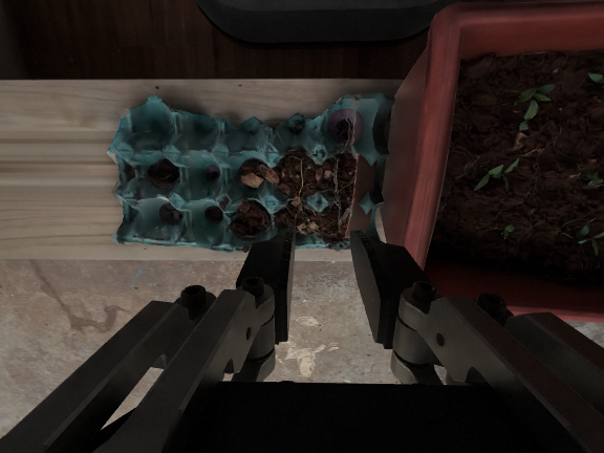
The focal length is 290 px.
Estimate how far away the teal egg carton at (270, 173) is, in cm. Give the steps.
True span ≈ 28.2 cm
Opposite edges: (119, 173), (379, 173)
Apparent span = 379 - 119 = 260 px
Depth = focal length × true span / apparent span = 290 × 28.2 / 260 = 31.5 cm
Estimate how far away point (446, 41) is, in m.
0.151
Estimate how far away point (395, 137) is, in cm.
27.7
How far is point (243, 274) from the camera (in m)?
0.080
